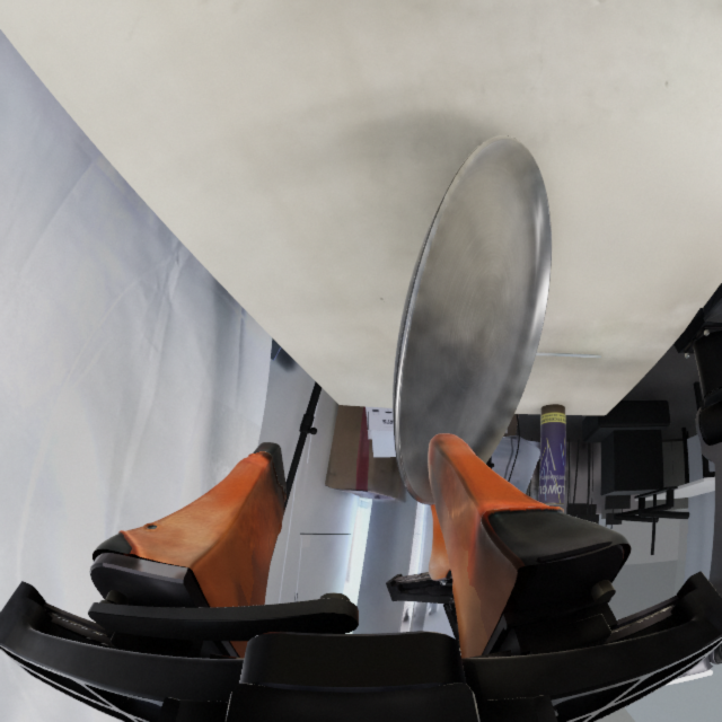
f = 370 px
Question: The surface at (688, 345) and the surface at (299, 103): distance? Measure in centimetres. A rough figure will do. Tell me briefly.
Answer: 59 centimetres

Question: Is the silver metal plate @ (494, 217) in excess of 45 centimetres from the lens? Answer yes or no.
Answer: no

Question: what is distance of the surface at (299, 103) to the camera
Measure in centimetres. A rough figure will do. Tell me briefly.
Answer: Around 24 centimetres.

